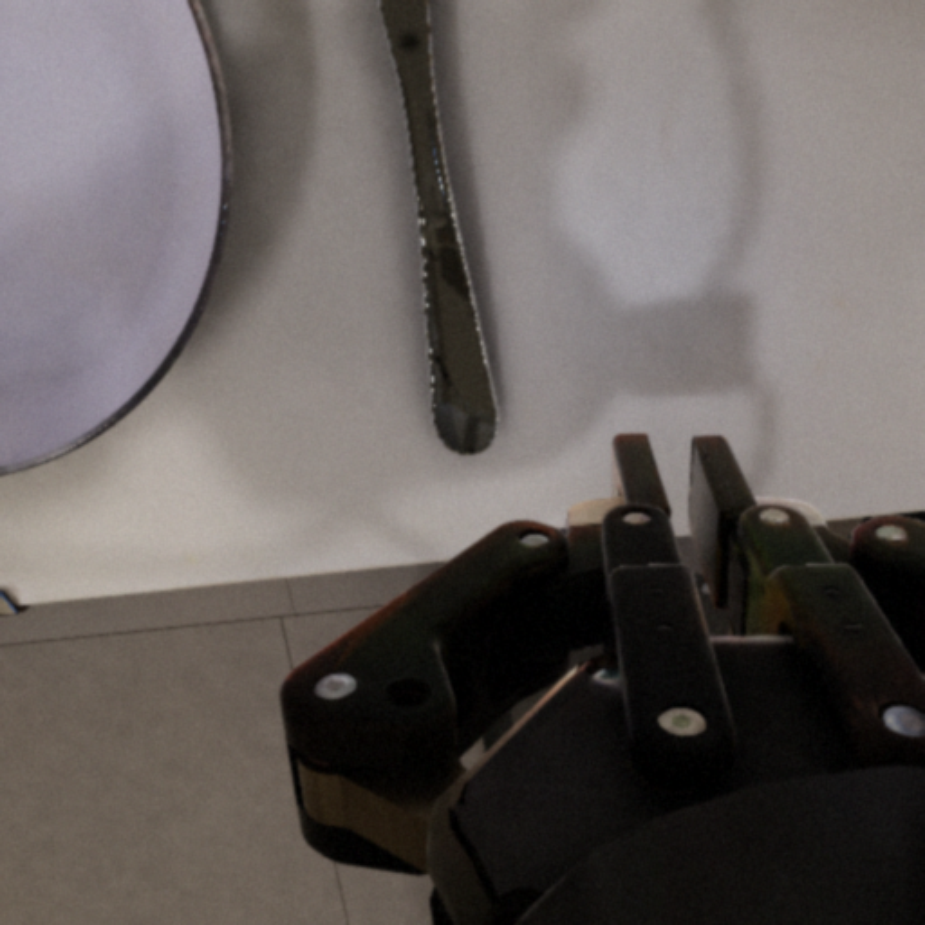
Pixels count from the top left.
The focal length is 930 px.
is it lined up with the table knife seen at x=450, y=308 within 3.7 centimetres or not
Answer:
Nope.
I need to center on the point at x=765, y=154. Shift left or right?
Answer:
Right.
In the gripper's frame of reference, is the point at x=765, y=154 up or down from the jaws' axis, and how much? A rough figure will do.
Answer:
Up by 6 centimetres.
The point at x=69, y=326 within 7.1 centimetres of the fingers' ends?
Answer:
Nope.
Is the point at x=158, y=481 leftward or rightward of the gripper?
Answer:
Left.
